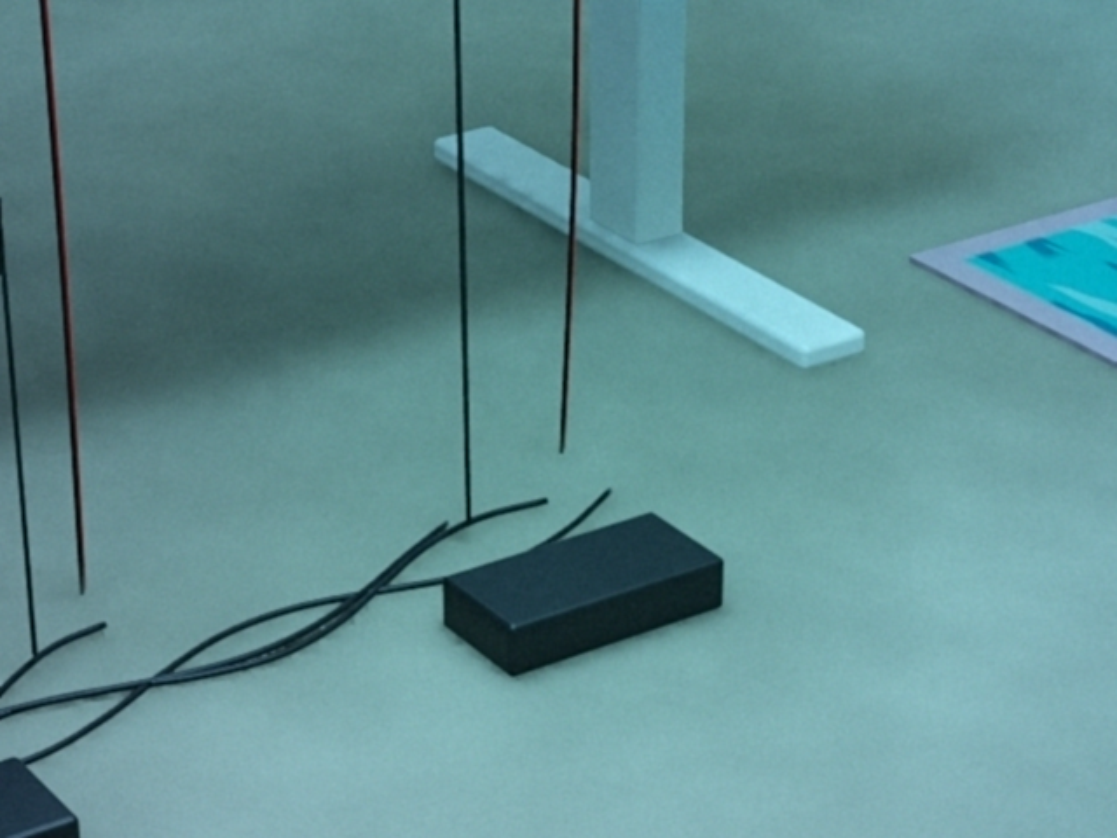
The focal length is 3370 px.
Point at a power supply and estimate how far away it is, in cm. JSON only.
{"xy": [500, 618], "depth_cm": 277.6}
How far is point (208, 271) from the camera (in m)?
3.549
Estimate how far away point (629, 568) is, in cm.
285.3
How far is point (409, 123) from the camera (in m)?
3.943
